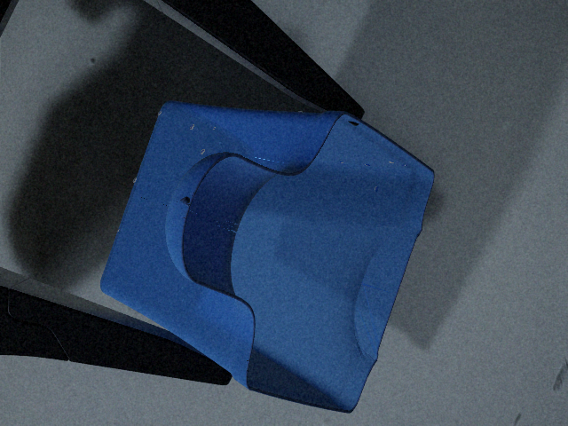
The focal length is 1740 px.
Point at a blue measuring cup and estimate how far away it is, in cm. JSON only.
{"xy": [242, 252], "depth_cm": 42.7}
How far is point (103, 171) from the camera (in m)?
0.466
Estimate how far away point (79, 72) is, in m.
0.470
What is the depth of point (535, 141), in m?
0.443
